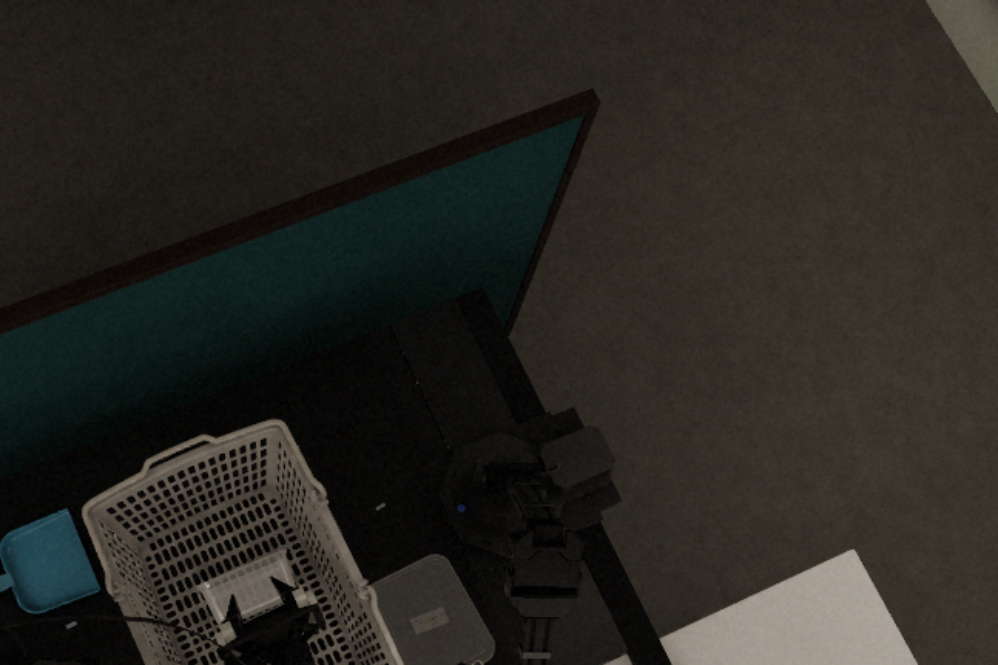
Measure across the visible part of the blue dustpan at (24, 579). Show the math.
Real size ~ 13.7 cm
Opposite edges: (7, 534), (38, 612)
Size in the image = sqrt((38 - 7)**2 + (612 - 534)**2) = 84 px
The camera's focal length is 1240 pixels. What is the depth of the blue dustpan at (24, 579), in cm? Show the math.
Depth = focal length * real size / size in the image = 1240 * 13.7 / 84 = 202.2 cm
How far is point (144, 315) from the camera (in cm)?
200.9
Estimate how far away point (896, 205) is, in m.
3.15
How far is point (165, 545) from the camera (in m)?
2.04
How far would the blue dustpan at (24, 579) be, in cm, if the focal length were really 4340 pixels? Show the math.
Depth = focal length * real size / size in the image = 4340 * 13.7 / 84 = 707.8 cm
